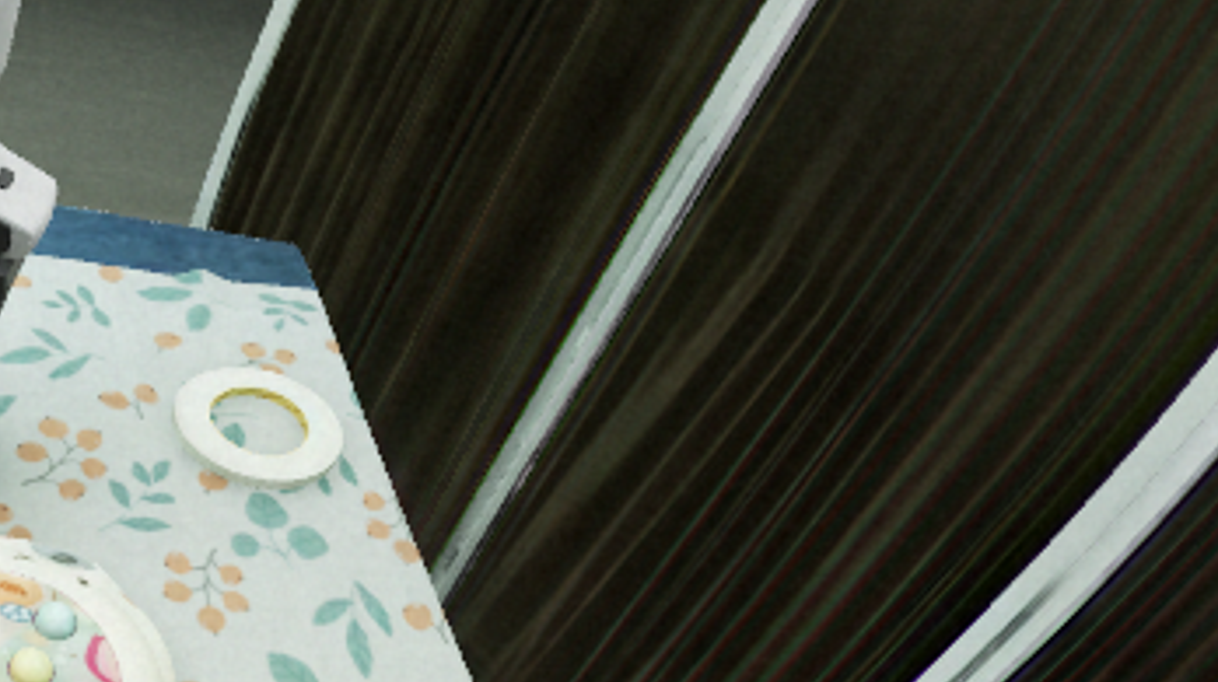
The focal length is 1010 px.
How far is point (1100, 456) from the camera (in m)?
0.763
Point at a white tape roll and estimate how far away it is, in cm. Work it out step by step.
Pixel: (323, 428)
Edges: (175, 401), (335, 454)
Size in pixels = √((335 − 175)² + (454 − 401)²) = 169 px
Actual size ≈ 12.8 cm
Distance from the camera = focal length × actual size / size in pixels = 1010 × 12.8 / 169 = 76.5 cm
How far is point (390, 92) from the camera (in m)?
1.080
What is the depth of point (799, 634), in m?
0.984
